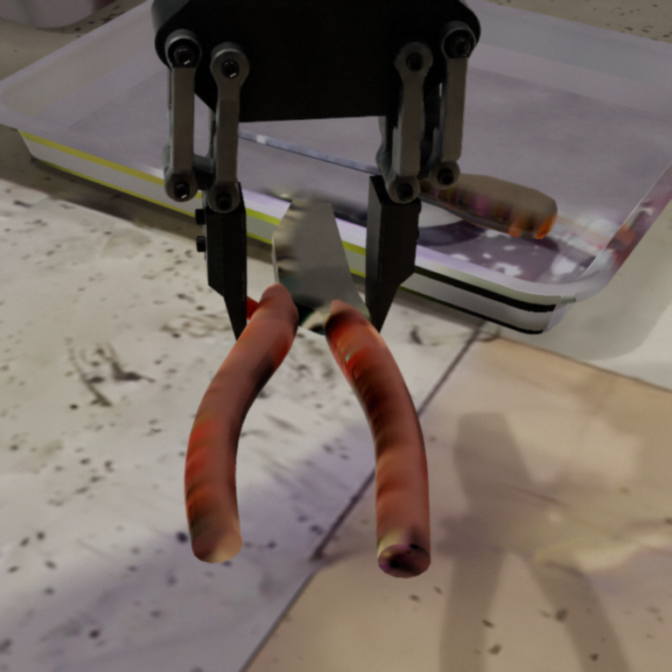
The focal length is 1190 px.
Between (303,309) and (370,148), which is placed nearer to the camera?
(303,309)

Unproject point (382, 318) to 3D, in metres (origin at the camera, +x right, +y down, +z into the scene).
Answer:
(0.016, -0.006, 0.400)

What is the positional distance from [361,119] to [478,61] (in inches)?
4.35

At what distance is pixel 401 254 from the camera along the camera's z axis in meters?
0.382

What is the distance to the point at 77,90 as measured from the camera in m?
0.781

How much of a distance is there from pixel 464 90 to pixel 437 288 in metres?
0.278

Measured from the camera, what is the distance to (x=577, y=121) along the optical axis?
0.781 meters

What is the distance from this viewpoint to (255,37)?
0.330 meters

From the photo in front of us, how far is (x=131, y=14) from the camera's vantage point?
819 mm

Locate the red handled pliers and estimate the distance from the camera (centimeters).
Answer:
(297,295), 40.8 centimeters

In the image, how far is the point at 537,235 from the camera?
2.157 ft

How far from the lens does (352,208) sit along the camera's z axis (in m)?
0.700

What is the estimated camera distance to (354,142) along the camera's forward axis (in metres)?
0.762

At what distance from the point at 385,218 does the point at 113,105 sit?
0.477 m

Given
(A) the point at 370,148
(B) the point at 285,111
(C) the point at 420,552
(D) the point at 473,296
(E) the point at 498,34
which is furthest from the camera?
(E) the point at 498,34

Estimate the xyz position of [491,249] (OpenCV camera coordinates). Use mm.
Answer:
(87, -48, 665)

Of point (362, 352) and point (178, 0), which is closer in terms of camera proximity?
point (178, 0)

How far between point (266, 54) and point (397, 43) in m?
0.037
